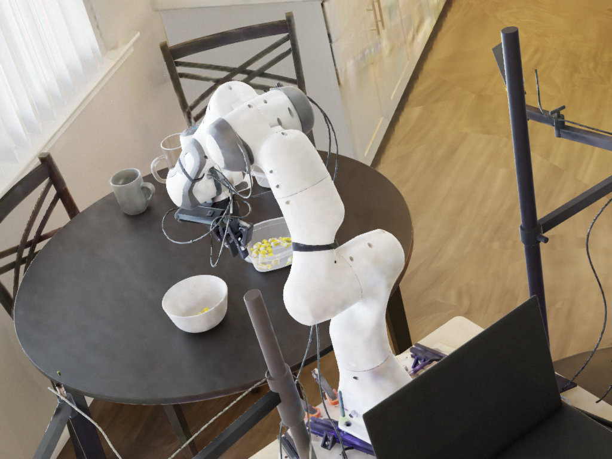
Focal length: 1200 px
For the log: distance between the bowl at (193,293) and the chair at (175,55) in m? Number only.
1.28
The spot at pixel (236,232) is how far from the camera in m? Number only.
2.83
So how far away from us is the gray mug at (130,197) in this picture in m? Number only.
3.31
